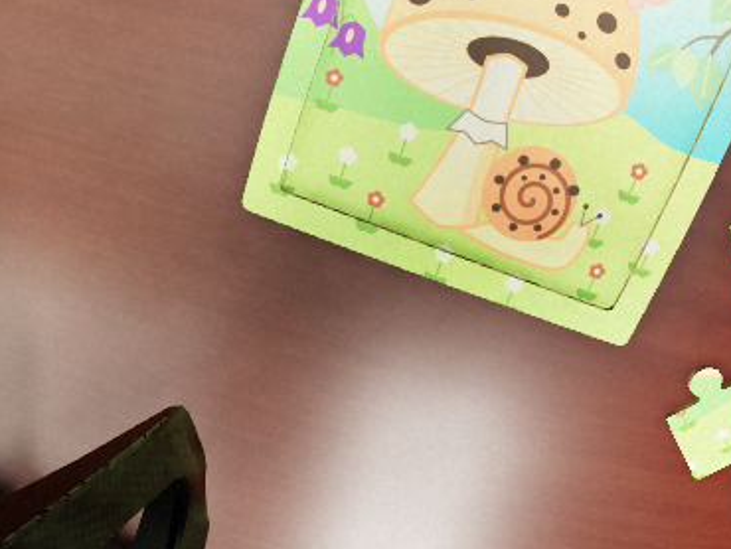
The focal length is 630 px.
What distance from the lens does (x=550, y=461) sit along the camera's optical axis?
0.804 ft

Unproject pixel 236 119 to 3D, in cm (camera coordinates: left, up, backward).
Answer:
(4.5, 5.2, -20.9)

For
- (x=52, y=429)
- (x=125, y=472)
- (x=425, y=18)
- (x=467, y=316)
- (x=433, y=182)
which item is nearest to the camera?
(x=125, y=472)

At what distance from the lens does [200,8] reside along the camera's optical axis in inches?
7.71

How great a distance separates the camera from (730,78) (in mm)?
169

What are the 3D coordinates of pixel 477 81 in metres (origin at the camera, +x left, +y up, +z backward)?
(-0.034, 0.060, -0.188)

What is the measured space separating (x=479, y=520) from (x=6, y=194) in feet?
0.806

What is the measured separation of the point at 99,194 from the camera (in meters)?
0.230

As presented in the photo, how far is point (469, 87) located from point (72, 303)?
0.605 feet

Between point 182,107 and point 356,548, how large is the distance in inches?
8.19

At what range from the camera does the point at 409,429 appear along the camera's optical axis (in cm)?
24.9

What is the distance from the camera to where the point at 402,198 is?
207 mm

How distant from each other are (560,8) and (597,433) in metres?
0.162

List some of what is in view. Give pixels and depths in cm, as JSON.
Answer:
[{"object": "mushroom puzzle board", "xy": [473, 54], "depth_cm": 18.4}]

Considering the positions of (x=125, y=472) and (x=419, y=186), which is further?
(x=419, y=186)

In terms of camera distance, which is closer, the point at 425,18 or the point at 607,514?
the point at 425,18

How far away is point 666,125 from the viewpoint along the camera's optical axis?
0.597ft

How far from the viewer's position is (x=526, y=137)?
0.630ft
